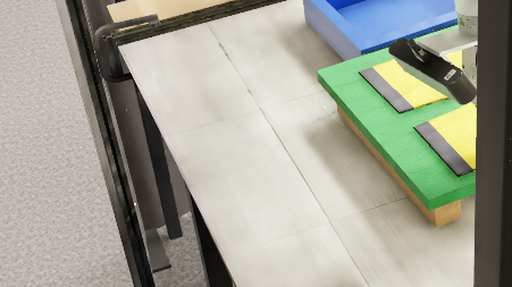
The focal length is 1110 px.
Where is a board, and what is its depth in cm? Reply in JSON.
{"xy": [382, 126], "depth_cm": 158.9}
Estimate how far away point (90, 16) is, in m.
2.40
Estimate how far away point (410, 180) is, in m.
1.49
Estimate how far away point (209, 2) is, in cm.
207.0
